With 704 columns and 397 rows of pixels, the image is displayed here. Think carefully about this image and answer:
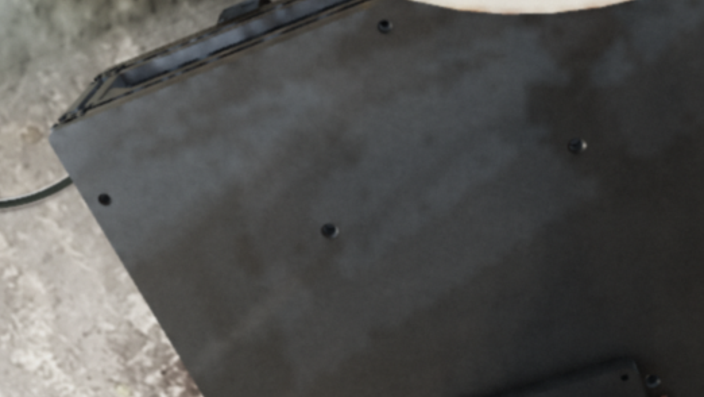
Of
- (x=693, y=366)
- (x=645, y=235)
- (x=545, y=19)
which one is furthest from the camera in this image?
(x=693, y=366)

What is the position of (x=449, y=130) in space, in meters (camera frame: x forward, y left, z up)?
(0.626, -0.068, 0.047)

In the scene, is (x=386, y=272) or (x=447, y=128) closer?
(x=447, y=128)

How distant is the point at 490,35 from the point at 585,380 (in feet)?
0.933

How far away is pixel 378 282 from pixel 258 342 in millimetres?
110

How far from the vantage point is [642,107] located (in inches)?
24.11

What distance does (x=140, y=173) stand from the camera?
651 mm

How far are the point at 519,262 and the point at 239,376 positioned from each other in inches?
9.56

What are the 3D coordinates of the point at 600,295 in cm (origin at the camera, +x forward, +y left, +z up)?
(68.1, -18.9, -7.3)

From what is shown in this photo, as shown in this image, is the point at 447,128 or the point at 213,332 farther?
the point at 213,332

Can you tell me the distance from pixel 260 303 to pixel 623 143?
294 millimetres

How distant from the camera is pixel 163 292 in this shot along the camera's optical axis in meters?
0.696

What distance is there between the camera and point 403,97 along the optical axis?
61.7 cm

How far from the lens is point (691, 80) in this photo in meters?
0.602

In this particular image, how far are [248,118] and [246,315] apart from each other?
164 millimetres

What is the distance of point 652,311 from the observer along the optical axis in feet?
2.250

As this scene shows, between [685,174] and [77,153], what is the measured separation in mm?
431

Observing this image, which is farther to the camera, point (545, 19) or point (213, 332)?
point (213, 332)

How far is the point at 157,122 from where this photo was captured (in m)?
0.633

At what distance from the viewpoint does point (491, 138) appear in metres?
0.627

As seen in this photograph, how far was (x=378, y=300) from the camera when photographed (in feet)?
2.268

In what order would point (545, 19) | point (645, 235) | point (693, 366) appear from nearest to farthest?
point (545, 19) → point (645, 235) → point (693, 366)

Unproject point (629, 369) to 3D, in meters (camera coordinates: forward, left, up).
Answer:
(0.693, -0.214, -0.132)
